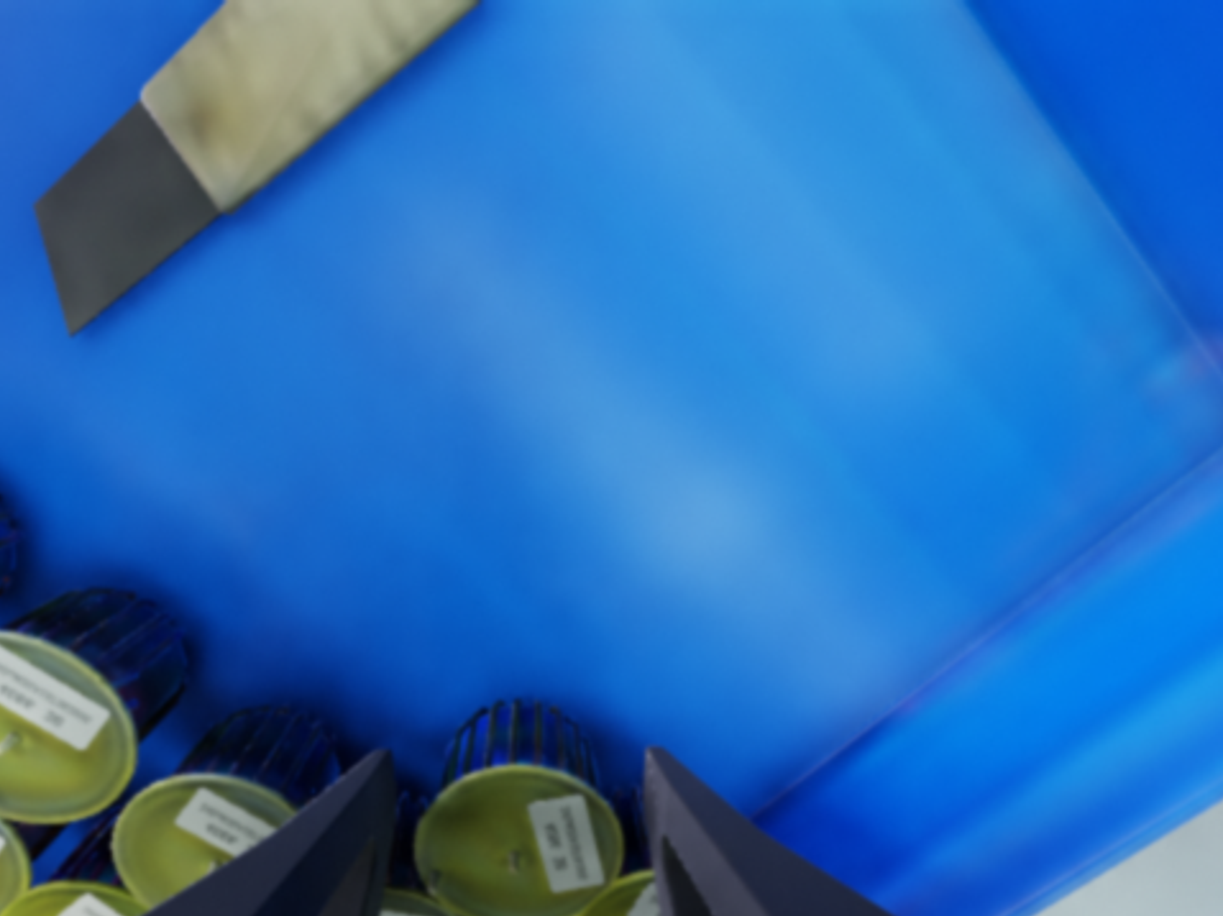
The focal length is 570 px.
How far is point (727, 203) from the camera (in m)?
0.092
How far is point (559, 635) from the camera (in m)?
0.115
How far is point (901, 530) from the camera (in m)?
0.109
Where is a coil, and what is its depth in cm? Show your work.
Location: (500, 779)
Endpoints: (414, 851), (598, 787)
Size in pixels = sqrt((598 - 414)^2 + (851 - 787)^2) = 195 px
True size ≈ 3.3 cm
Distance = focal length * true size / size in pixels = 570 * 3.3 / 195 = 9.6 cm
